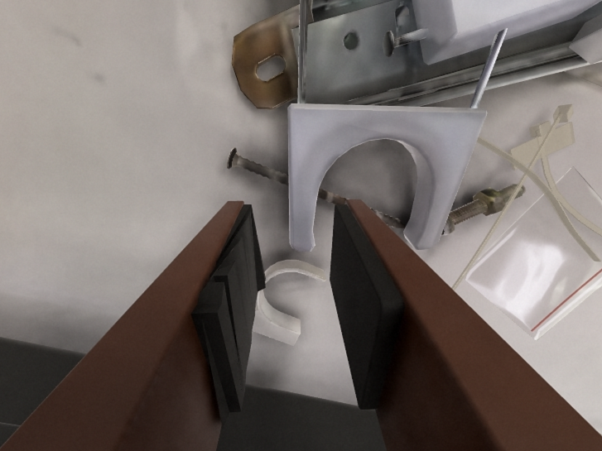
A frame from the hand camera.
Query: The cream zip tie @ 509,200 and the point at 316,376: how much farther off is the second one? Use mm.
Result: Around 31 mm deeper.
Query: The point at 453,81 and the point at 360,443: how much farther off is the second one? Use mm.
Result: Around 26 mm deeper.
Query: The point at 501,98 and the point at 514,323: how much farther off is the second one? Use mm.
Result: Around 24 mm deeper.
